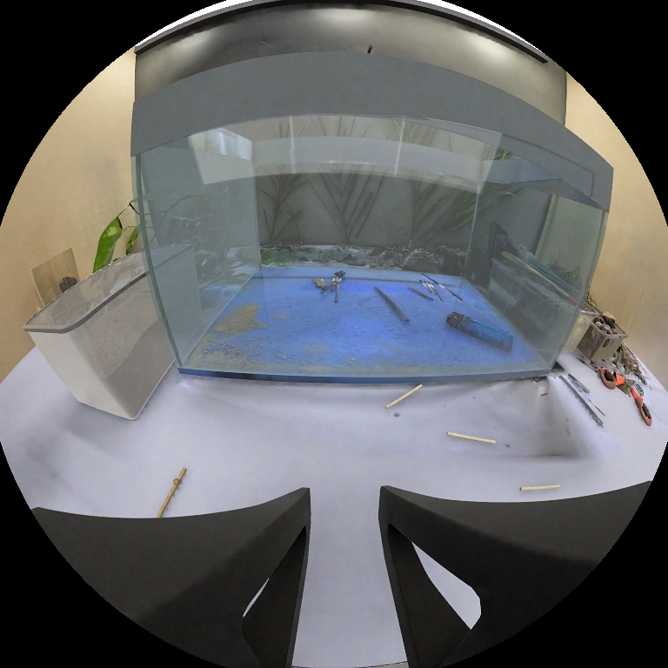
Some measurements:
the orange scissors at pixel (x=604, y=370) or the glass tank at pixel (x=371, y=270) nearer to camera The glass tank.
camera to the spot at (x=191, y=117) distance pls ~8.3 cm.
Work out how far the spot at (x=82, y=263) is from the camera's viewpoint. ~31.2 cm.
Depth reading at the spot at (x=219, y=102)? ~8.0 cm.
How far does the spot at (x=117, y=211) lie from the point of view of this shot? ~38.6 cm.
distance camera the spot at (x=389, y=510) ~5.4 cm.
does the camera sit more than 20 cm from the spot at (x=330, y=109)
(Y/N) N.
